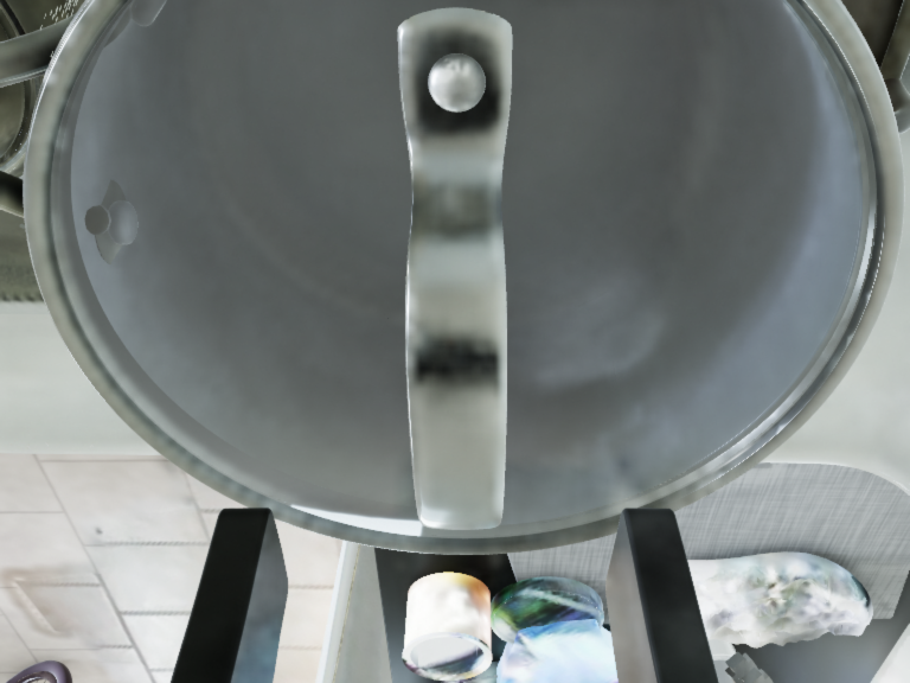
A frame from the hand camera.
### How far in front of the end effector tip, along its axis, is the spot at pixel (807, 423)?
18.1 centimetres.

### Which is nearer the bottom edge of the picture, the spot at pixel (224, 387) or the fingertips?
The fingertips.

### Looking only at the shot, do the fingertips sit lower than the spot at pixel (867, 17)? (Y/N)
Y.

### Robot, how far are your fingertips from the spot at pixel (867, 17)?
23.0 centimetres.

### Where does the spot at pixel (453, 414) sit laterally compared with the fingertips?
Right 0.1 centimetres.

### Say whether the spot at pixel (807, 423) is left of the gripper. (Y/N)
N.

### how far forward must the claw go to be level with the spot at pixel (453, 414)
1.6 centimetres.

